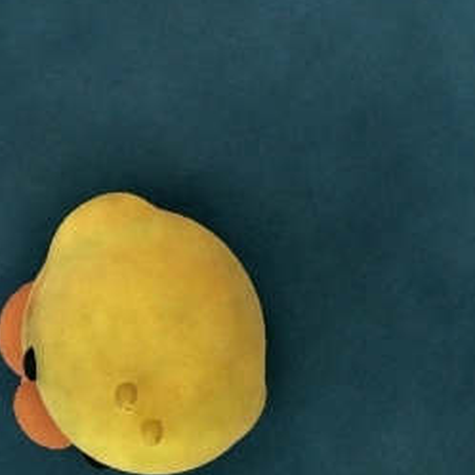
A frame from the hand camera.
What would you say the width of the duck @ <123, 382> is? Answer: Approximately 32 millimeters.
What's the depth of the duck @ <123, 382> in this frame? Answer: Approximately 144 millimeters.
